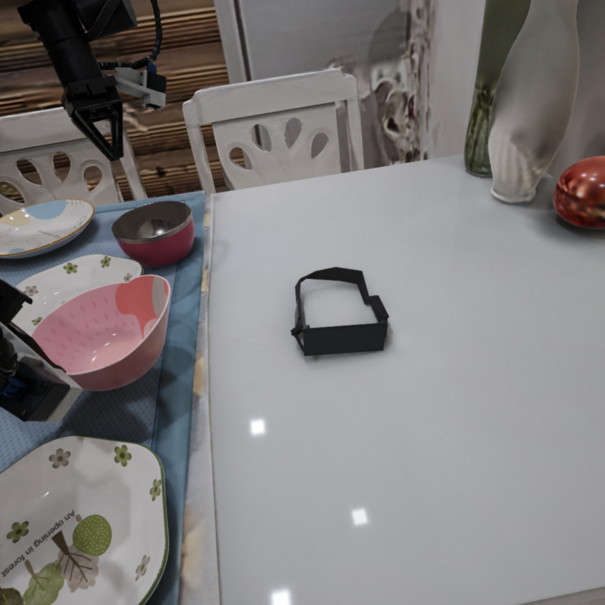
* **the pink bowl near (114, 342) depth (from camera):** 484 mm
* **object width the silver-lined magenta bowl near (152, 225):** 111 mm
